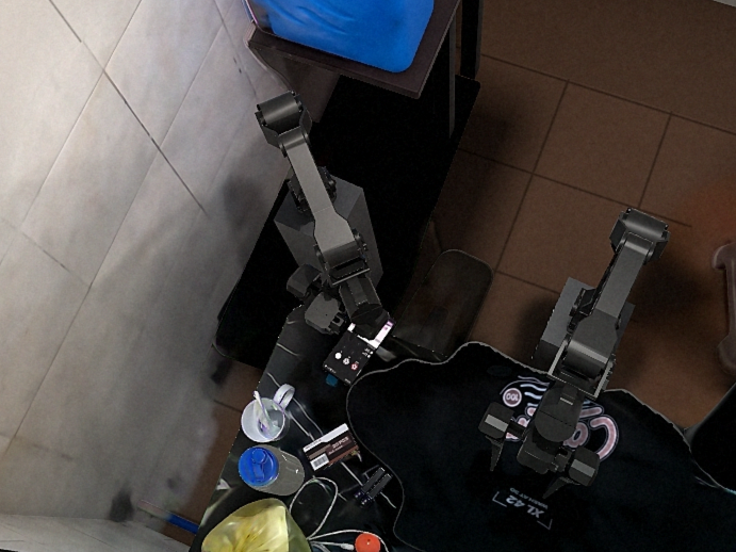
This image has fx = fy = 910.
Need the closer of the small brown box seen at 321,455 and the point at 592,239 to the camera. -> small brown box seen at 321,455
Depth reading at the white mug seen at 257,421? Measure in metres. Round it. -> 1.8
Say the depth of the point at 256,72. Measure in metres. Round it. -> 2.1
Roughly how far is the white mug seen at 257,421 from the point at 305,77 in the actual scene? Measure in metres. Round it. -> 1.0
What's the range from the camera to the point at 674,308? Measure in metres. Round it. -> 2.4
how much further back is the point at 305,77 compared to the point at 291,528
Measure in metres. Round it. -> 0.7
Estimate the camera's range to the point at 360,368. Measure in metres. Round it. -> 1.8
